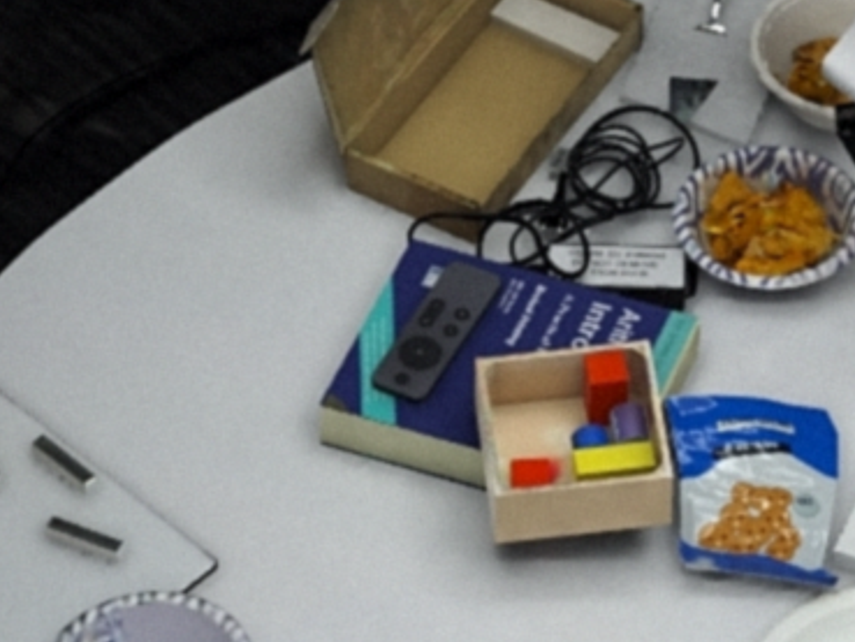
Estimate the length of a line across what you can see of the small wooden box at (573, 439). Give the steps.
Real size ≈ 14.5 cm
Edge pixels: (563, 347), (583, 532)
Size in the image = √((583 - 563)² + (532 - 347)²) = 186 px
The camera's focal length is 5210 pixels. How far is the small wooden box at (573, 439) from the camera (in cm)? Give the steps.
Depth = focal length × real size / size in the image = 5210 × 14.5 / 186 = 406.2 cm
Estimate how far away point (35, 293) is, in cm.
403.9
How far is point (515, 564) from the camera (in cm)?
388.3
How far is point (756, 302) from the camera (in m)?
4.070
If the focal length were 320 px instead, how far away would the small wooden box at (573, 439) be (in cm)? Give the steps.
Depth = focal length × real size / size in the image = 320 × 14.5 / 186 = 24.9 cm
